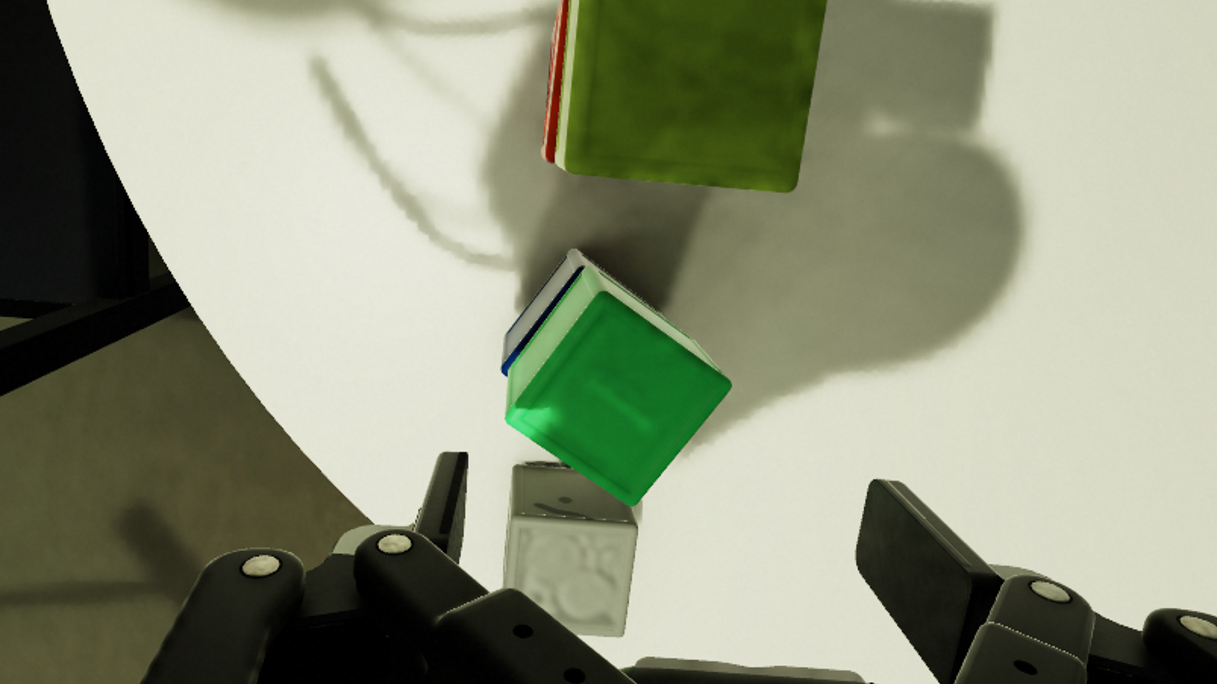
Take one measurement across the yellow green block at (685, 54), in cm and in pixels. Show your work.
True size ≈ 5.6 cm
Opposite edges: (565, 43), (816, 68)
Size in the image = √((816 - 565)² + (68 - 43)²) = 252 px
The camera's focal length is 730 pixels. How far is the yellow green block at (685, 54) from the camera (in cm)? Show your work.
Depth = focal length · true size / size in the image = 730 · 5.6 / 252 = 16.2 cm
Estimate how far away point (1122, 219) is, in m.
0.325
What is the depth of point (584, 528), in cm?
29.4
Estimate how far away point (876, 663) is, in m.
0.372
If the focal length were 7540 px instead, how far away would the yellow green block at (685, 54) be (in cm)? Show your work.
Depth = focal length · true size / size in the image = 7540 · 5.6 / 252 = 167.6 cm
